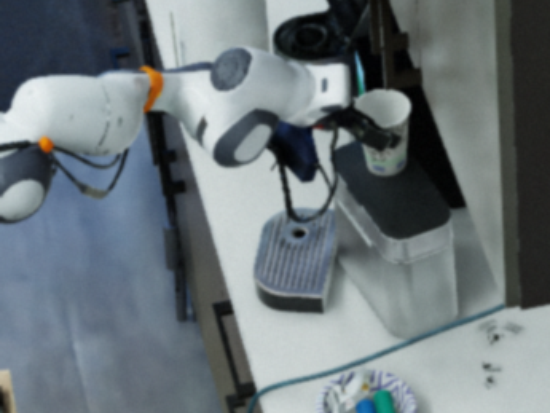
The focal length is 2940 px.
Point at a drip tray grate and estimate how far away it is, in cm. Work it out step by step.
Location: (305, 243)
Endpoints: (258, 242), (329, 256)
Size in the image = √((329 − 258)² + (256 − 242)²) = 72 px
True size ≈ 11.9 cm
Distance = focal length × true size ÷ size in the image = 2940 × 11.9 ÷ 72 = 485.9 cm
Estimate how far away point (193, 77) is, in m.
4.310
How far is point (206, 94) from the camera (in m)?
4.288
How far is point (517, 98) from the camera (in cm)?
350.9
